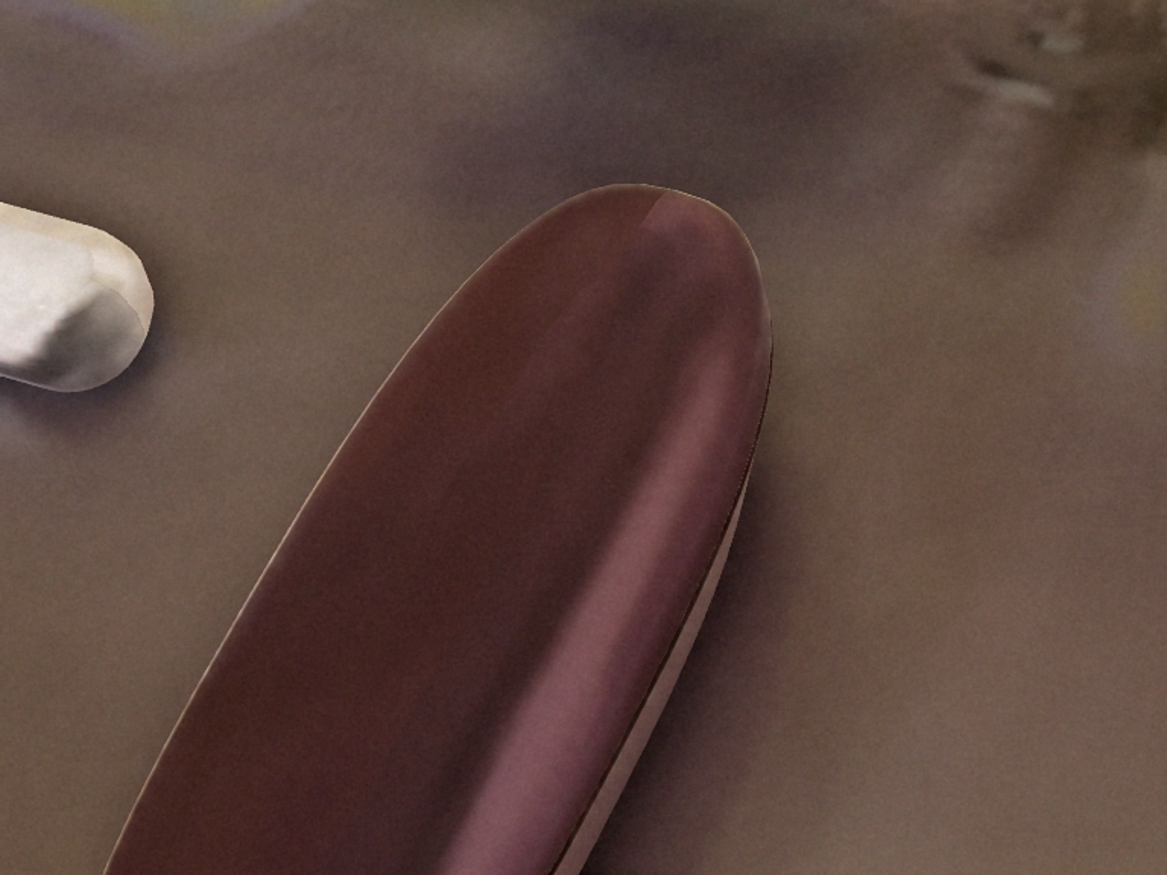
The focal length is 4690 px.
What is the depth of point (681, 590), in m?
0.592
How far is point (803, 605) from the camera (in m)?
0.625
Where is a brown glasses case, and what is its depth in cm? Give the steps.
Position in the image: (499, 512)
Edges: (313, 488), (676, 680)
Size in the image = sqrt((676 - 313)^2 + (680 - 488)^2) = 411 px
Physical size: about 5.2 cm
Distance from the camera = focal length * physical size / size in the image = 4690 * 5.2 / 411 = 59.3 cm
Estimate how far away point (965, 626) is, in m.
0.619
